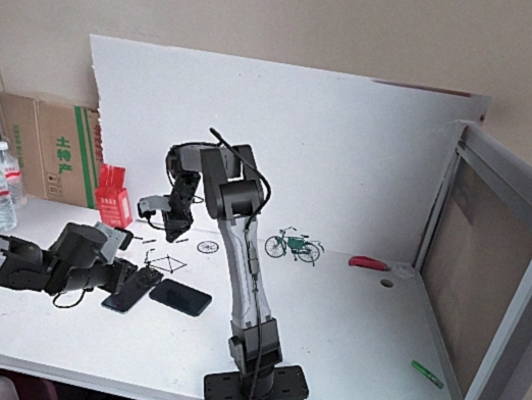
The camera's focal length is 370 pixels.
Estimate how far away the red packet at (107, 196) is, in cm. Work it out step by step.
True size ≈ 9.5 cm
Endpoints: (96, 198), (127, 193)
Size in pixels = √((127 − 96)² + (198 − 193)²) = 31 px
Depth = focal length × true size ÷ size in pixels = 370 × 9.5 ÷ 31 = 113.4 cm
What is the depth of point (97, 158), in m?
1.237
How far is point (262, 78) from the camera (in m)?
0.990
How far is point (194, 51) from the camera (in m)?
0.989
